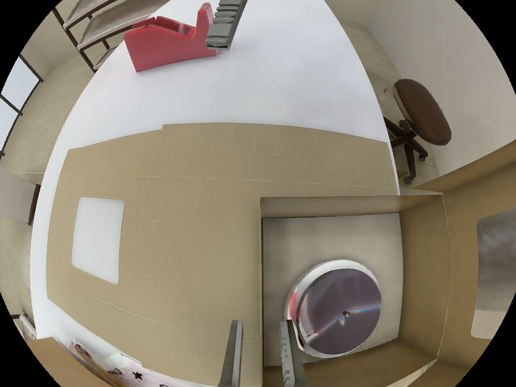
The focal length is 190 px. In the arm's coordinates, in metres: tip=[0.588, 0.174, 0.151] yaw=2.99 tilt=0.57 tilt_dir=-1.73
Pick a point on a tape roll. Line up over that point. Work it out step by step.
Tape roll: pixel (321, 314)
Going straight down, the gripper lands at: (260, 303)
Error right in the image ≈ 0.046 m
Error up in the image ≈ -0.002 m
Image right, in the arm's axes = (cos(yaw), sin(yaw)) = (cos(2.99), sin(2.99)) = (-0.989, 0.151)
Image up, in the arm's axes = (-sin(yaw), cos(yaw)) = (-0.151, -0.989)
Move = error right × image right + error up × image up = 0.046 × (-0.989, 0.151) + (-0.002) × (-0.151, -0.989) = (-0.045, 0.009) m
Goal = tip + move = (0.588, 0.174) + (-0.045, 0.009) = (0.543, 0.183) m
Length of the move = √((-0.045)² + 0.009²) = 0.046 m
Already lined up (within 0.02 m)? 0.046 ≥ 0.02, so no
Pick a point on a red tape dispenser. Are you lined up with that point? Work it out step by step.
Red tape dispenser: pixel (161, 37)
Going straight down, the gripper lands at: (260, 303)
Error right in the image ≈ -0.156 m
Error up in the image ≈ 0.346 m
Image right, in the arm's axes = (cos(yaw), sin(yaw)) = (cos(2.99), sin(2.99)) = (-0.989, 0.151)
Image up, in the arm's axes = (-sin(yaw), cos(yaw)) = (-0.151, -0.989)
Move = error right × image right + error up × image up = -0.156 × (-0.989, 0.151) + 0.346 × (-0.151, -0.989) = (0.102, -0.366) m
Goal = tip + move = (0.588, 0.174) + (0.102, -0.366) = (0.690, -0.192) m
Length of the move = √(0.102² + (-0.366)²) = 0.380 m
Lined up (within 0.02 m)? 0.380 ≥ 0.02, so no
